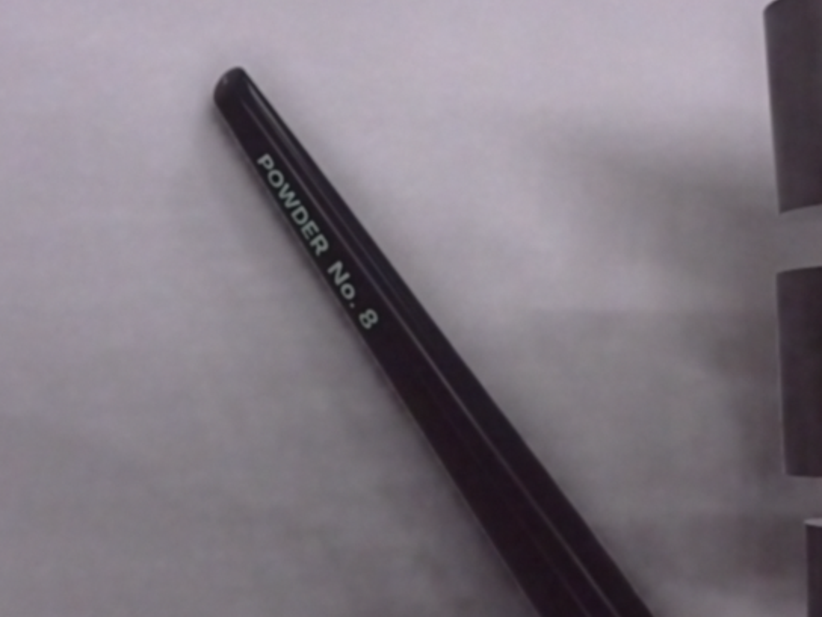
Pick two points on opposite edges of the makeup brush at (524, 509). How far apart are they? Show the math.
Physical size ≈ 1.1 cm
Edges: (487, 536), (558, 485)
Size in pixels = √((558 − 487)² + (536 − 485)²) = 87 px
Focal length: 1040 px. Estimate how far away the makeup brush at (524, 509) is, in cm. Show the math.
Depth = focal length × physical size ÷ size in pixels = 1040 × 1.1 ÷ 87 = 13.1 cm
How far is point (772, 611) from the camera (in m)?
0.15
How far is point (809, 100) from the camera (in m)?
0.12
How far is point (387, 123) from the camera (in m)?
0.14
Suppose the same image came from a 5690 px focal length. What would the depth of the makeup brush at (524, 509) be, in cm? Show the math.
Depth = focal length × physical size ÷ size in pixels = 5690 × 1.1 ÷ 87 = 71.9 cm
